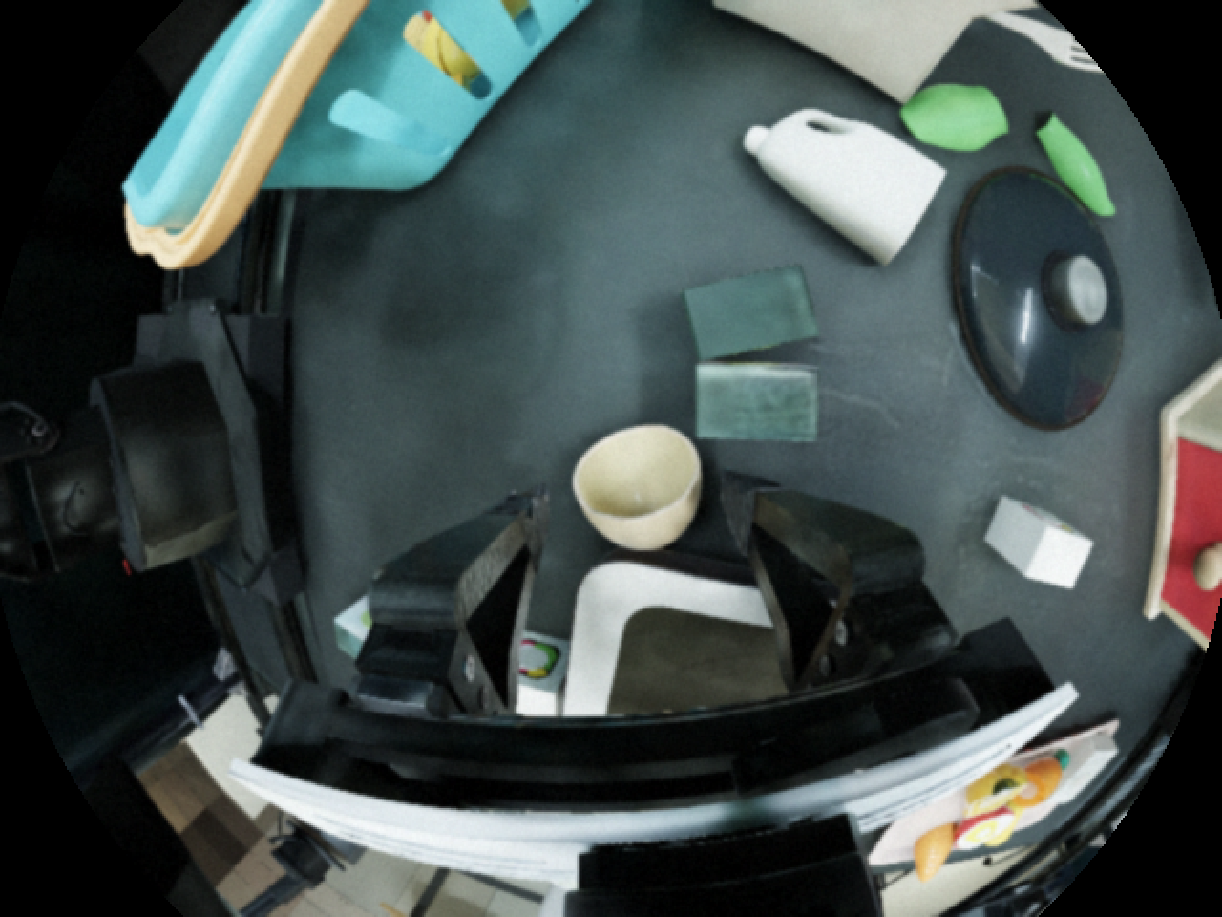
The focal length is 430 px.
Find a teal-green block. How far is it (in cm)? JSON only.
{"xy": [726, 411], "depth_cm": 12.1}
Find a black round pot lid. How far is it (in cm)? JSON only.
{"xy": [1045, 279], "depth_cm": 9.6}
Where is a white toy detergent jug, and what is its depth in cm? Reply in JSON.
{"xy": [900, 184], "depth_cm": 9.5}
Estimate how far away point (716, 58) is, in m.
0.120
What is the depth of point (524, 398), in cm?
17.6
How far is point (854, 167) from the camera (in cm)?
10.1
